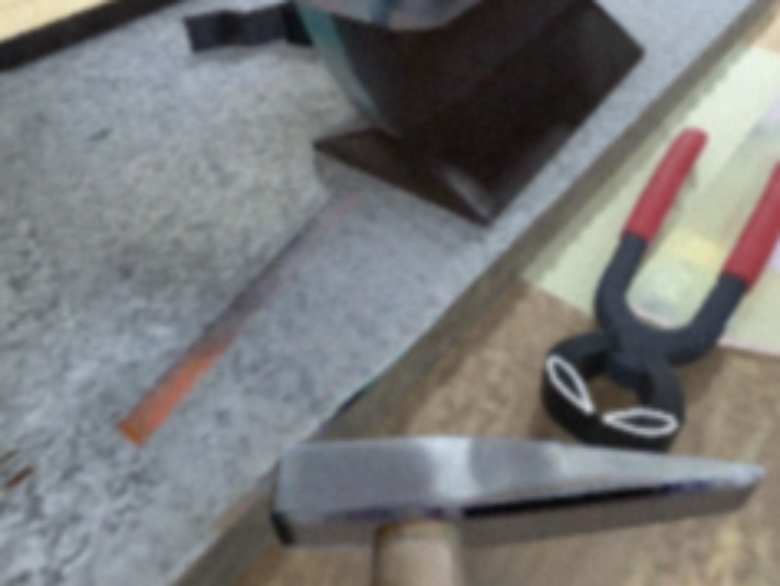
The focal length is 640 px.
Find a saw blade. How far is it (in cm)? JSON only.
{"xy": [156, 413], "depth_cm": 22.3}
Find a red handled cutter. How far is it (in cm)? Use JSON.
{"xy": [580, 360], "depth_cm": 24.9}
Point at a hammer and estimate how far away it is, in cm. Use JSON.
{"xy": [449, 495], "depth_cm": 16.6}
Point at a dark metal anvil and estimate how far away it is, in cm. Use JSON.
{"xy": [403, 1], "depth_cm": 21.2}
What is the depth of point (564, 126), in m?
0.337
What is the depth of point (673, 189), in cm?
33.0
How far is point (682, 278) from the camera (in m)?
0.304
